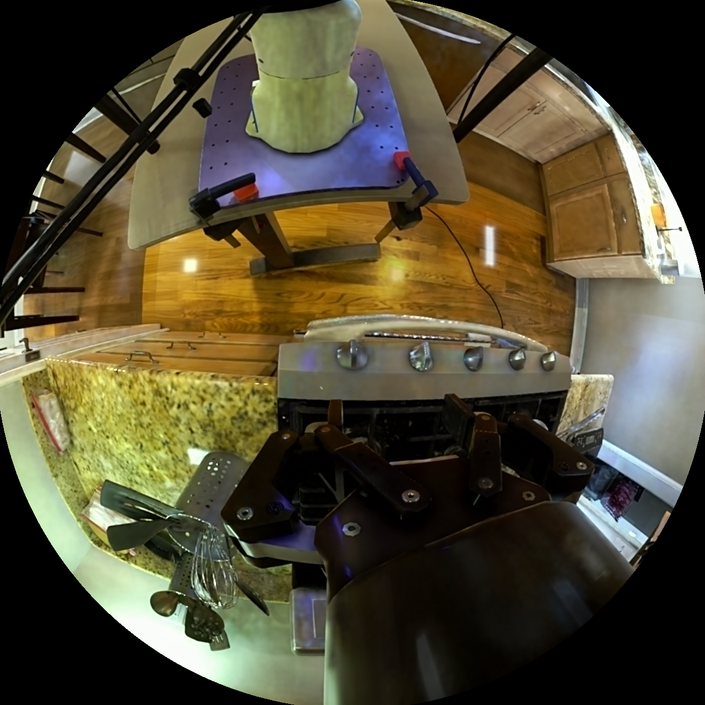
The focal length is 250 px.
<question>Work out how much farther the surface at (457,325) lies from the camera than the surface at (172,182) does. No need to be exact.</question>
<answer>Approx. 23 cm.</answer>
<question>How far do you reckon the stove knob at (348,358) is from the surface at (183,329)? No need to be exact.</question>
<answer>Approx. 125 cm.</answer>
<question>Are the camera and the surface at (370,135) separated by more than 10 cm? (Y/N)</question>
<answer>Y.</answer>
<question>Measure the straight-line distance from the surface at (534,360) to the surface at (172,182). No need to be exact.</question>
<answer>Approx. 84 cm.</answer>
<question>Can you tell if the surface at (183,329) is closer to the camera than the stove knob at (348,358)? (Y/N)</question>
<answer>N.</answer>
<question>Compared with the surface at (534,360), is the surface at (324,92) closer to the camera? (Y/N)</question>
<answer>Y.</answer>
